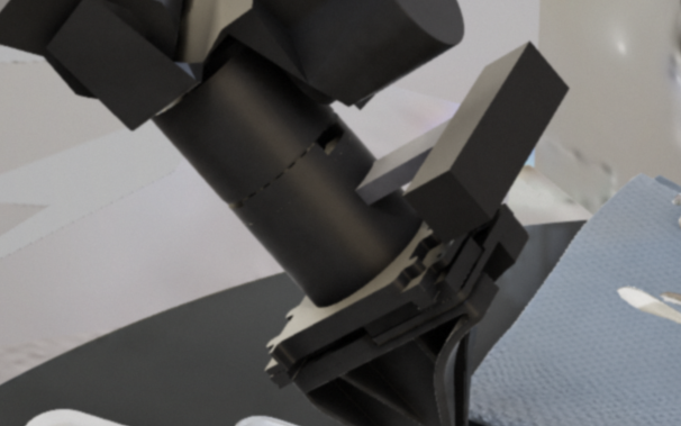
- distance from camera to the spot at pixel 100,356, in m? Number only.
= 1.50
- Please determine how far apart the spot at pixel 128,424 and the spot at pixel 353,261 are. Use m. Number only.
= 0.34
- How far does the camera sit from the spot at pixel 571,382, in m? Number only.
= 1.45
